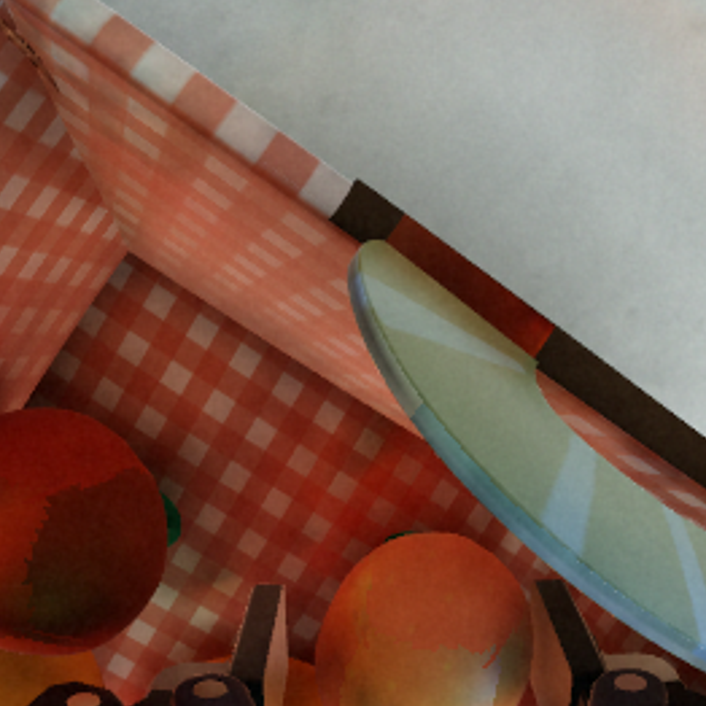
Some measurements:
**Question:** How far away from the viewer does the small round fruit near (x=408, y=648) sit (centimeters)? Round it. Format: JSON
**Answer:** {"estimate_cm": 14}

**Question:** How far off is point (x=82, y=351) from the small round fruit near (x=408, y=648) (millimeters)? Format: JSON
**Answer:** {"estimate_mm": 86}

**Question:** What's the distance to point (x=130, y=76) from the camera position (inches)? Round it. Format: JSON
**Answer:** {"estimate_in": 3}

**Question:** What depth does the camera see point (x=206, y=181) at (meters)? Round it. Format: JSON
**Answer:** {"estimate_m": 0.09}

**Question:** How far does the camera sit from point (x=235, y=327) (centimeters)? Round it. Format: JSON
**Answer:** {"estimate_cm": 17}

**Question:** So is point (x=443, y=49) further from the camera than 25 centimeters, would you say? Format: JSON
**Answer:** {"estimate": false}

